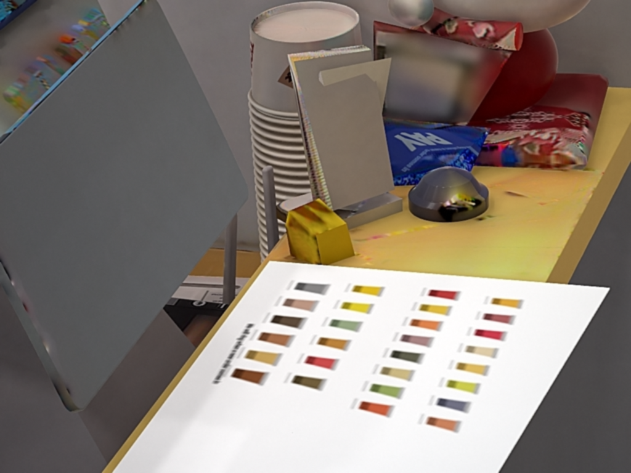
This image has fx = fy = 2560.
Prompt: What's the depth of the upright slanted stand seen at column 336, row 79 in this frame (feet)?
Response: 7.3 feet

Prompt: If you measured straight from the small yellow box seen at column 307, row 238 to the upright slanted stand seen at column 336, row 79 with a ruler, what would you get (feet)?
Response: 0.5 feet

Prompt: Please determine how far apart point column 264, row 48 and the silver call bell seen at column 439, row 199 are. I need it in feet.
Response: 1.1 feet

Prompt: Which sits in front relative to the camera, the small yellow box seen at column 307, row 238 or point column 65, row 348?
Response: Point column 65, row 348

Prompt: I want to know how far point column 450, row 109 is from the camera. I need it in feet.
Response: 7.8 feet

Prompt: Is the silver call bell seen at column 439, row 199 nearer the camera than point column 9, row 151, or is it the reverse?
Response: Point column 9, row 151

